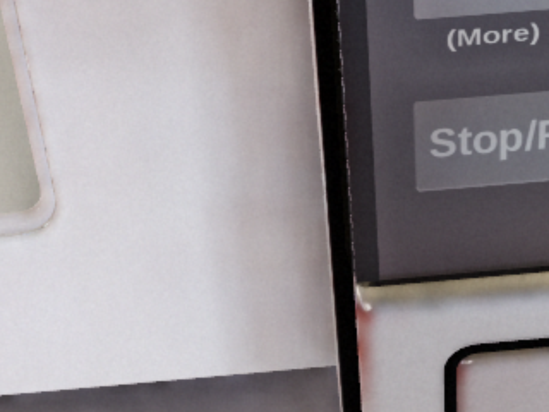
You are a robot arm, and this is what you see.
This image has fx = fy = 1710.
**Depth of the point at 431,95 from the viewer? (Unit: cm) Just the number.**
18.0

**Is the point at 148,205 less than 10 cm away from where the picture was taken?**
No.

**am i right that the point at 357,133 is further from camera than the point at 208,59**
No.

**Which is more close to camera, the point at 417,333 or the point at 198,323?**
point at 417,333

